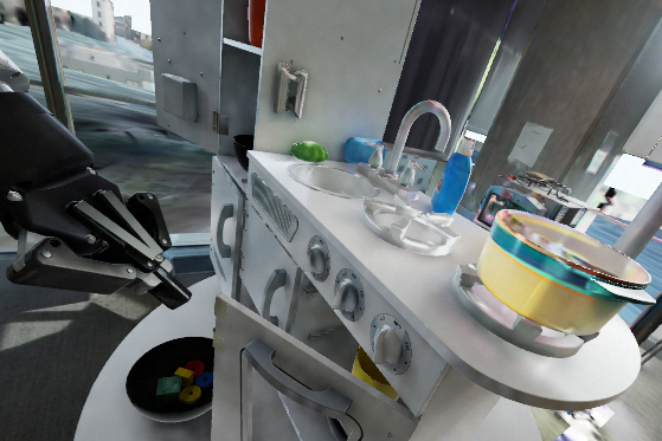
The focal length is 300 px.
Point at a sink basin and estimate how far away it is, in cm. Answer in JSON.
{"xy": [322, 181], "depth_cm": 58.3}
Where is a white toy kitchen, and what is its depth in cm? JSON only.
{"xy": [323, 281], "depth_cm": 37.5}
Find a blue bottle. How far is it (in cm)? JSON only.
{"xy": [461, 166], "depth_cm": 47.8}
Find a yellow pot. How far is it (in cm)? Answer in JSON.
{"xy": [584, 286], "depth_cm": 21.1}
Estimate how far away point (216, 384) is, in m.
0.405
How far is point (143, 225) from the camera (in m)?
0.273
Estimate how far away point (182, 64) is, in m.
0.704
